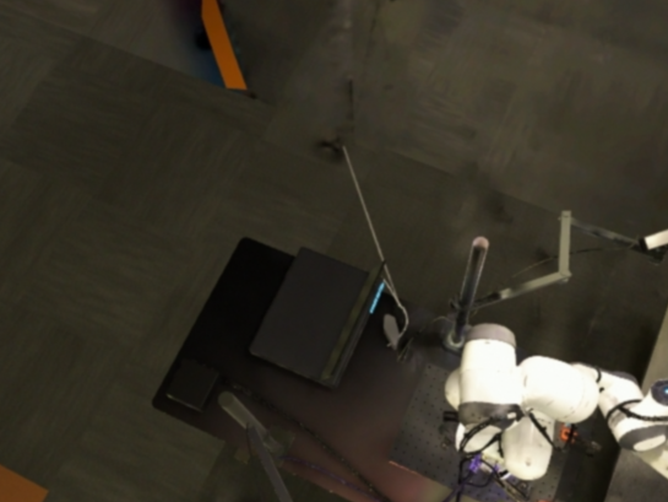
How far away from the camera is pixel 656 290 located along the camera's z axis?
10.492ft

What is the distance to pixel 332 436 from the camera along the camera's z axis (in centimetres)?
211.4

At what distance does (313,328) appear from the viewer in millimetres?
2181

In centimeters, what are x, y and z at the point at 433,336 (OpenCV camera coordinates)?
(29.7, 25.7, 220.5)

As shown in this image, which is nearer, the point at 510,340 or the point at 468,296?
the point at 510,340

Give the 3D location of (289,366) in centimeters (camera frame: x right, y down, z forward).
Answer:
(-12.6, 33.2, 214.3)

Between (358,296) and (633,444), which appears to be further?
(358,296)

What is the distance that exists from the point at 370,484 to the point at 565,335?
4.796 feet

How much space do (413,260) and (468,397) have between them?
1.973 meters

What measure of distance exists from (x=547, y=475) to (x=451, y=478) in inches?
10.32

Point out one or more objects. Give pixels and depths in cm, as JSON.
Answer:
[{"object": "robot desk", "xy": [408, 415], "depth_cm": 210.8}, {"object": "black computer equipment", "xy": [315, 329], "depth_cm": 217.9}]

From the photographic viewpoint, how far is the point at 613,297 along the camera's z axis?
320.2cm

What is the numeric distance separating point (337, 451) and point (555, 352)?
1.399 metres

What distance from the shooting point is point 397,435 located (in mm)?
2087

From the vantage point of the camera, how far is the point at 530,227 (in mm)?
3374

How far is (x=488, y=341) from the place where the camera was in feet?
4.708

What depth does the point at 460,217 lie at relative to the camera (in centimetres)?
342.6

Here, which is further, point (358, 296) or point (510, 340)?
point (358, 296)
